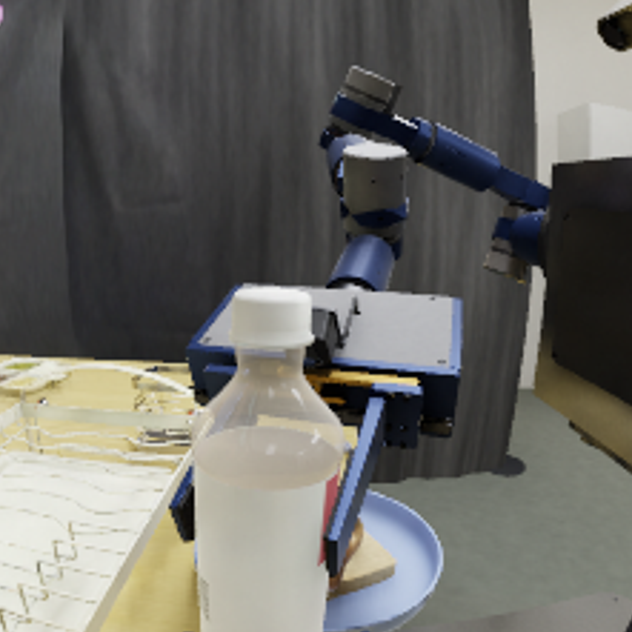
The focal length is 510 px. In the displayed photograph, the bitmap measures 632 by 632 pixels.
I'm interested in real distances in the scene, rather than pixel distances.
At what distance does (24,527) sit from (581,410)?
0.570 meters

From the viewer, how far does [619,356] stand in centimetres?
41.2

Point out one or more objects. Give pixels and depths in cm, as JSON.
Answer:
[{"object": "water bottle", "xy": [281, 581], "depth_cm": 18.5}, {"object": "bread slice", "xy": [378, 561], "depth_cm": 39.8}]

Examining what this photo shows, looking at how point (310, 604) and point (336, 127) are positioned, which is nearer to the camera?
point (310, 604)

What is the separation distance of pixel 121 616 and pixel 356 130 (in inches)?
23.81

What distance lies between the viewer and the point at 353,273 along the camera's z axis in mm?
359

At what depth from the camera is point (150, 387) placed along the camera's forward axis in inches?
23.09

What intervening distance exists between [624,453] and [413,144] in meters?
0.467

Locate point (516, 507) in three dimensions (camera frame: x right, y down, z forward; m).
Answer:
(0.796, 0.729, 1.812)

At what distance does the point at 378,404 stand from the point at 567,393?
13.64 inches

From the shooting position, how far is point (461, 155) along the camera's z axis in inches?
26.78

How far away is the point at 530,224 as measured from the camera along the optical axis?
0.670 m

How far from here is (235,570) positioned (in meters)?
0.183

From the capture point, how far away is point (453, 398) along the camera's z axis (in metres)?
0.259

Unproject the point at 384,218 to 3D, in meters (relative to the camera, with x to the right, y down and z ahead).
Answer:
(0.057, -0.080, 0.417)

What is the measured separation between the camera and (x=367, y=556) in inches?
15.99

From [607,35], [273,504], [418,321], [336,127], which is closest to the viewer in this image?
[273,504]

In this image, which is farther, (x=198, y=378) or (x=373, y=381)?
(x=198, y=378)
